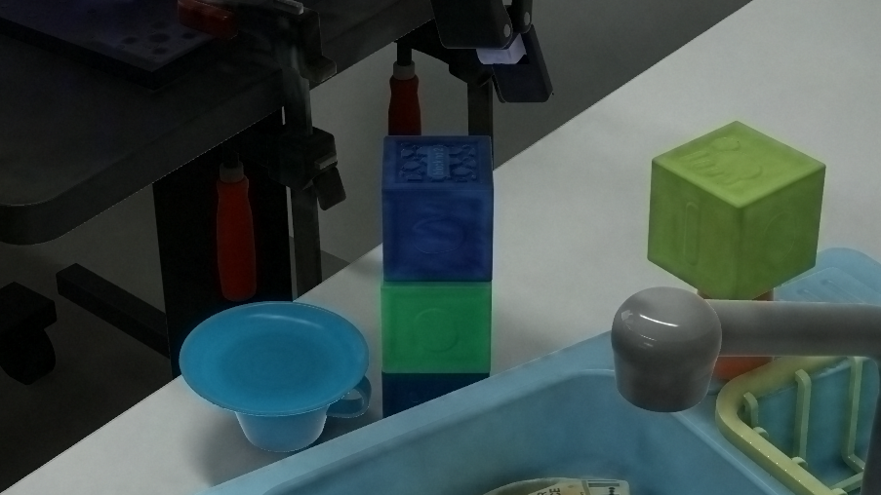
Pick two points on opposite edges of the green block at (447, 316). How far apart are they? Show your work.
True size ≈ 5.5 cm
Opposite edges: (380, 316), (491, 316)
Apparent size = 491 - 380 = 111 px
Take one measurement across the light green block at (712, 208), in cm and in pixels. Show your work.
True size ≈ 7.4 cm
Opposite edges: (649, 202), (820, 220)
Apparent size = sqrt((820 - 649)^2 + (220 - 202)^2) = 172 px
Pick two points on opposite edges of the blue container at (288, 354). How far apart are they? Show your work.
True size ≈ 9.8 cm
Opposite edges: (179, 358), (369, 358)
Apparent size = 369 - 179 = 190 px
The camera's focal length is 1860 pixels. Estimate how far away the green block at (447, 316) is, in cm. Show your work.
Distance = focal length * true size / apparent size = 1860 * 5.5 / 111 = 92.2 cm
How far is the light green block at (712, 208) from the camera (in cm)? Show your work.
Distance = focal length * true size / apparent size = 1860 * 7.4 / 172 = 80.0 cm
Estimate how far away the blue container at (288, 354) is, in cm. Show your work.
Distance = focal length * true size / apparent size = 1860 * 9.8 / 190 = 95.9 cm
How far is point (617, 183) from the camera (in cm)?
119.4
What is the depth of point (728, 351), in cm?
57.7
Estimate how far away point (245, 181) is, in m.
1.177
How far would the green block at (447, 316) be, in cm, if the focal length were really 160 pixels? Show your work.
Distance = focal length * true size / apparent size = 160 * 5.5 / 111 = 7.9 cm
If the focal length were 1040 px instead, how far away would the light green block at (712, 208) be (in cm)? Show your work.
Distance = focal length * true size / apparent size = 1040 * 7.4 / 172 = 44.7 cm
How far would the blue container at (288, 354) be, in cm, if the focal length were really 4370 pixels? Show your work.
Distance = focal length * true size / apparent size = 4370 * 9.8 / 190 = 225.4 cm
